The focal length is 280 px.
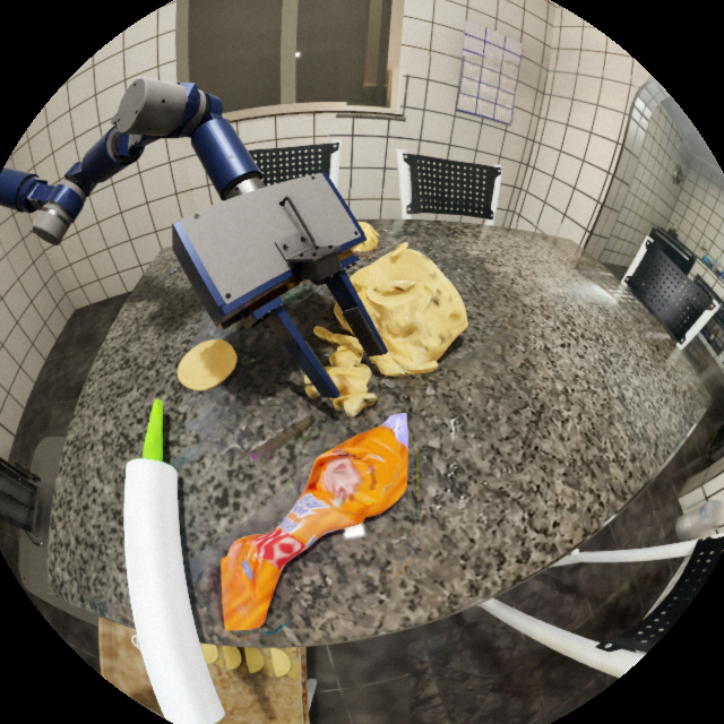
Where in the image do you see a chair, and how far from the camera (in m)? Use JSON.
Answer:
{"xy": [533, 630], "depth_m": 0.196}

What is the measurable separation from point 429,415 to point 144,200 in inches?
77.37

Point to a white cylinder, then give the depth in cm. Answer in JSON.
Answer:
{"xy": [148, 544], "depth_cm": 12.6}

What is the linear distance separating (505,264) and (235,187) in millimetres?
501

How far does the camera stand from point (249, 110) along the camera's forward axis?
99.1 cm

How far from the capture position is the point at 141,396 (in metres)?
0.254

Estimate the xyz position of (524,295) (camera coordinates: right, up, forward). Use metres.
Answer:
(0.280, 0.114, 0.421)

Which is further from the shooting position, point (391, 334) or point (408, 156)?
point (408, 156)

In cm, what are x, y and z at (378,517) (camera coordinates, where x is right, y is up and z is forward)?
(1.3, -12.4, 20.0)

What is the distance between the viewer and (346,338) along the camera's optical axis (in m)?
0.310

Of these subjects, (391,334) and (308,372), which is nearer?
(308,372)

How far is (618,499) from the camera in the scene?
0.633 ft

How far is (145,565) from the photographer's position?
0.115m

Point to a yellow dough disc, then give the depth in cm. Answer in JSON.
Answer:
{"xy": [197, 373], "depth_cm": 27.6}

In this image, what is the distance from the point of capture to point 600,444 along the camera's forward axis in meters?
0.240

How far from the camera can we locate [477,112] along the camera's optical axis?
46.60 inches

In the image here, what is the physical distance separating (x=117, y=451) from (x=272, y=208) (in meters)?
0.287

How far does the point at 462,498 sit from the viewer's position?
21.1 cm

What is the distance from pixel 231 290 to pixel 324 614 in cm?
24.5

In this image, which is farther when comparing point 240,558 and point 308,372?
point 308,372
